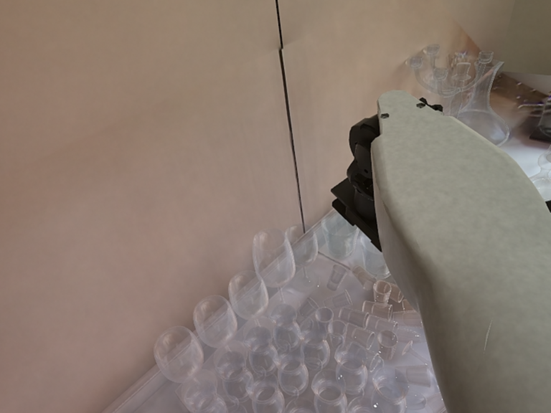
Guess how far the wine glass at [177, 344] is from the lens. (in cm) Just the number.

56.8

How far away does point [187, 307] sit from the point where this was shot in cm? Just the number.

62.0

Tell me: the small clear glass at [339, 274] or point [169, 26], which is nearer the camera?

point [169, 26]

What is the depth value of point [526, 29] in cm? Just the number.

142.4

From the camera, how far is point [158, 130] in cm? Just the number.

46.0

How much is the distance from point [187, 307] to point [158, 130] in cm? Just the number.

32.8

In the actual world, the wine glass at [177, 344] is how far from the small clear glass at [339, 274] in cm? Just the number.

35.0

